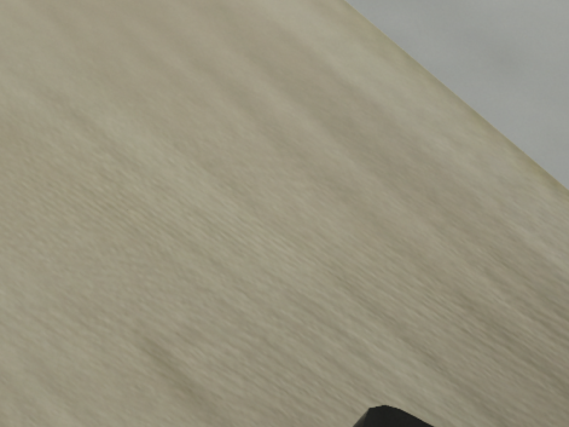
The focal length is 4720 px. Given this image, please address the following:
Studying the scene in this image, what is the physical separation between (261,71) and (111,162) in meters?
0.088

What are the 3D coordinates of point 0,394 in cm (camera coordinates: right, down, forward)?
(-9.5, 6.1, 158.8)

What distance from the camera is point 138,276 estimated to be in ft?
5.422

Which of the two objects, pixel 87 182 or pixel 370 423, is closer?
pixel 370 423

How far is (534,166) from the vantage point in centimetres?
173.4

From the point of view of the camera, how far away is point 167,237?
167.4cm

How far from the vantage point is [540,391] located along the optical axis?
5.307ft

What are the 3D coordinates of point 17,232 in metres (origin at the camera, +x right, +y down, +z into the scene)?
(-0.094, 0.007, 1.668)

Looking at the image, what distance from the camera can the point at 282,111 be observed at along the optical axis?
174.9 cm

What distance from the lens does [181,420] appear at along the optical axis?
158.5 centimetres

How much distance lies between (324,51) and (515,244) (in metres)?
0.138

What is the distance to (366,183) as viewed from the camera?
1.714m

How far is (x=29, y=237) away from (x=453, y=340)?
15.5 cm

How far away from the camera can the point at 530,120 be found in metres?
3.178

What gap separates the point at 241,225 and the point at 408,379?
104 millimetres

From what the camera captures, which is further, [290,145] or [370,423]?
[290,145]

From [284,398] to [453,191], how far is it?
5.82 inches

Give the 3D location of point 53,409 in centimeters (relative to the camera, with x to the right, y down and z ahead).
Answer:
(-7.7, 6.6, 158.4)

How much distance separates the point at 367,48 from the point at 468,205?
0.107 meters

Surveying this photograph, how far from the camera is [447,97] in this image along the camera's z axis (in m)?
1.768
